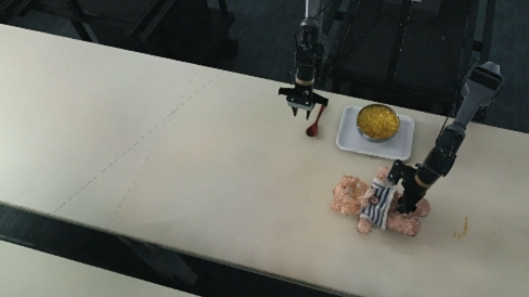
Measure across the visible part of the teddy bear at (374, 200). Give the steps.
Real span ≈ 29.7 cm
Edges: (343, 174), (415, 235)
Span in the image = √((415 - 343)² + (235 - 174)²) = 94 px
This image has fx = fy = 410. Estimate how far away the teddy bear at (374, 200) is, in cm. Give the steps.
Distance = focal length × real span / span in the image = 410 × 29.7 / 94 = 129.5 cm
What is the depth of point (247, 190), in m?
1.349
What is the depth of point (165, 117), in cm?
150.3
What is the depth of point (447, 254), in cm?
124.4
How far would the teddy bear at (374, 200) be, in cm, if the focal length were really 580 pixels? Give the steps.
Distance = focal length × real span / span in the image = 580 × 29.7 / 94 = 183.3 cm
